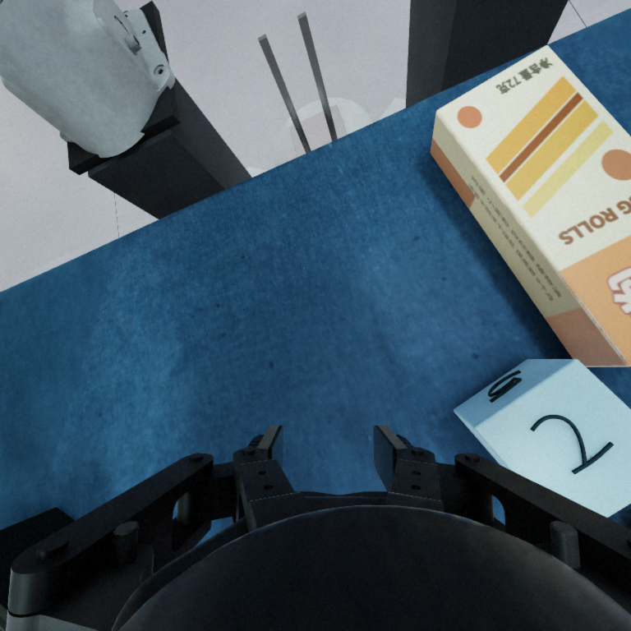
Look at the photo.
From where the picture was taken, the surface at <594, 319> is about 183 millimeters away.
To face the surface at <470, 188> head-on, the hand should translate 122 millimeters to the right and 182 millimeters up.
To reach the surface at <549, 220>, the hand has to go right.
You point straight at the surface at <594, 319> after moving 170 millimeters to the right and 69 millimeters up.
In the gripper's frame, the surface at <549, 220> sits relative to its pointing line, up or down, at 137 millimeters up.
In camera coordinates, the surface at <470, 188> has a depth of 241 millimeters.
In the gripper's forward direction, the gap from the tips to the surface at <549, 220> measures 34 millimeters.
